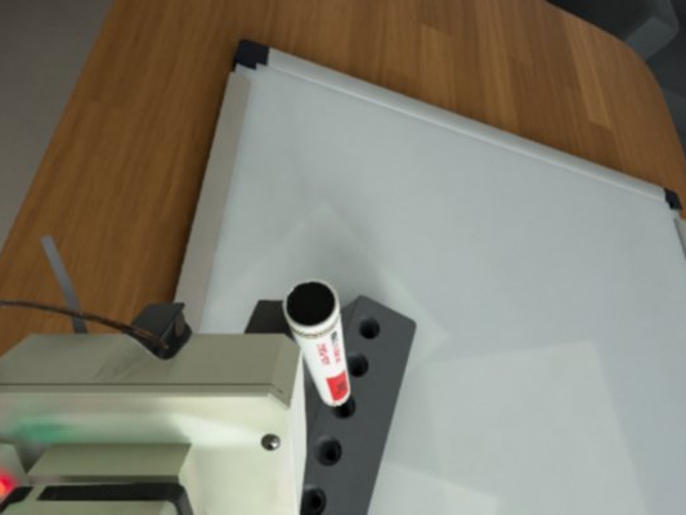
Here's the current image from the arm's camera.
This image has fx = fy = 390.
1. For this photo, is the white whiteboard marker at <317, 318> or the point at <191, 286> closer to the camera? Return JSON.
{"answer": "white whiteboard marker at <317, 318>"}
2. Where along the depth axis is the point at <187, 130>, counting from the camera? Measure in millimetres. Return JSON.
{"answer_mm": 313}
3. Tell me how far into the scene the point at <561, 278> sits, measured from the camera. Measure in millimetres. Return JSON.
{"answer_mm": 396}
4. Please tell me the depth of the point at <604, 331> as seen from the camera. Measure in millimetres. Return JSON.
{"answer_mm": 390}
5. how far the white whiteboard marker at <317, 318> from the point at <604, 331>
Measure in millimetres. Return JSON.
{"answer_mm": 385}
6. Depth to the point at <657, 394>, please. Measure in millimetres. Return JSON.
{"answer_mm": 385}
